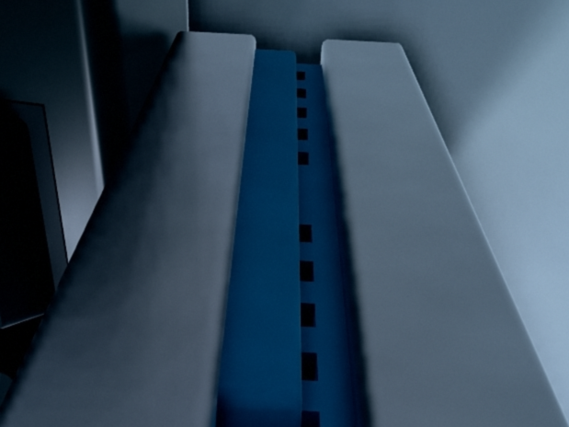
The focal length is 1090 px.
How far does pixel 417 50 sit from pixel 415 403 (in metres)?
0.052

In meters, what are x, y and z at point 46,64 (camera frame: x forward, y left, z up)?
(0.071, 0.016, 0.010)

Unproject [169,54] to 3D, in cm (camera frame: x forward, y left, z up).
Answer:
(7.5, 0.8, 1.1)

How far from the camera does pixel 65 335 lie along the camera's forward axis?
40mm

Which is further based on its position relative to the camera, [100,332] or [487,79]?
[487,79]

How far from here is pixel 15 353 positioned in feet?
0.275

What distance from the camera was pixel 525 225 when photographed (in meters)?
0.091

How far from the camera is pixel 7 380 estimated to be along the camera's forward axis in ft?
0.273

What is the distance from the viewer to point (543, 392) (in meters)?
0.039

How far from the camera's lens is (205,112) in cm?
6.4

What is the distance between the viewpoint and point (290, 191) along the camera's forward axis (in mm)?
55

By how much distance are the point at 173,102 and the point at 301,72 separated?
0.015 metres

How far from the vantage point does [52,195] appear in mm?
77

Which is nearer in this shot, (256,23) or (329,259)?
(329,259)

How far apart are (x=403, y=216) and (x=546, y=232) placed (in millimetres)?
43

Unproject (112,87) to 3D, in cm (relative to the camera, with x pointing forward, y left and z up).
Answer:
(7.2, 1.1, 0.8)

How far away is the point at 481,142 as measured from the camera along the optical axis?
8.8cm
